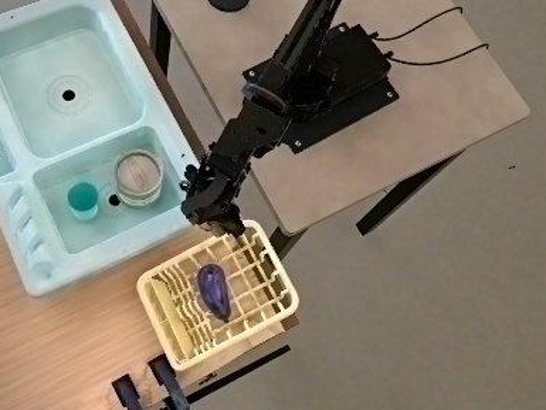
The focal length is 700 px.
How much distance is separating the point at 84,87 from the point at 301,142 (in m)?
0.335

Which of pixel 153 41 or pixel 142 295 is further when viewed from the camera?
pixel 153 41

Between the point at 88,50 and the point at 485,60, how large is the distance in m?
0.655

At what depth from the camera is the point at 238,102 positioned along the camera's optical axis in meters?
1.083

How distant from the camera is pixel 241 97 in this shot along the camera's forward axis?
1087 millimetres

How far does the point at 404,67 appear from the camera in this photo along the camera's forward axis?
116.0cm

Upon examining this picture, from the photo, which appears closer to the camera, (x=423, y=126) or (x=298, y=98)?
(x=298, y=98)

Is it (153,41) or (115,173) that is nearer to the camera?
(115,173)

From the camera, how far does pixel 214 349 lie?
0.893 metres

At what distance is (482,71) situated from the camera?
3.887 feet

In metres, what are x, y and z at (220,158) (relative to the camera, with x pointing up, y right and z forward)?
(0.046, -0.052, 0.694)

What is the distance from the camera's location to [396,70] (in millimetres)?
1155

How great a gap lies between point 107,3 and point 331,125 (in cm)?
38.4

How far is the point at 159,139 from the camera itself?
36.70 inches

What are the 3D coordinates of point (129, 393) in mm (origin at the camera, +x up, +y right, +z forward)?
(-231, -177, 881)

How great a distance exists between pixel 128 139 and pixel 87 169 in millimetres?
72

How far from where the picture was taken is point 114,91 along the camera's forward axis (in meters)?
1.003
